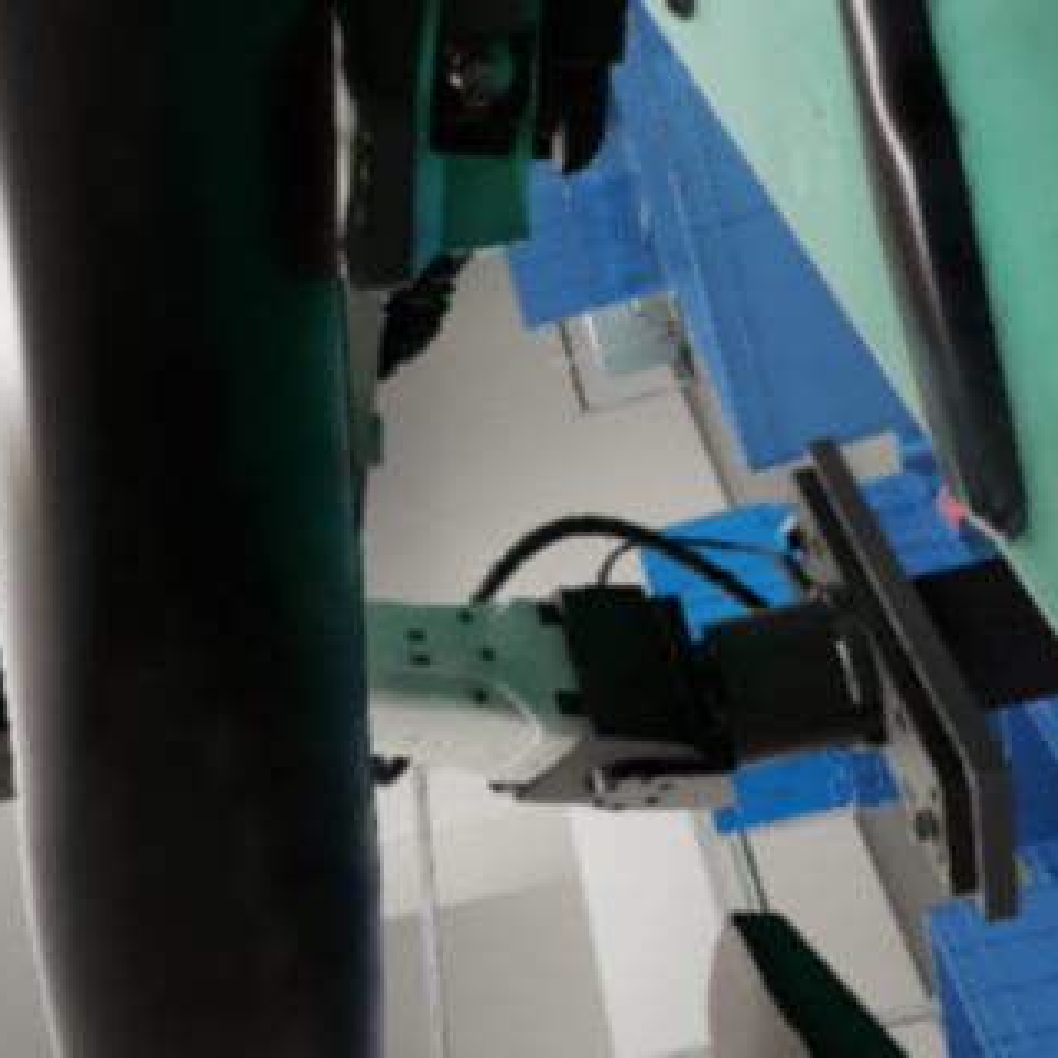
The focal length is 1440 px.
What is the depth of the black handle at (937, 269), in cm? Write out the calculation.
Real span ≈ 2.7 cm
Edge pixels: (889, 279), (981, 261)
Span in pixels = sqrt((981 - 889)^2 + (279 - 261)^2) = 94 px
Distance = focal length * real span / span in pixels = 1440 * 2.7 / 94 = 41.4 cm
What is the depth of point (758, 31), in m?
0.602
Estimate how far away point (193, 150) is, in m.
0.096
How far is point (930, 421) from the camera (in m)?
0.424
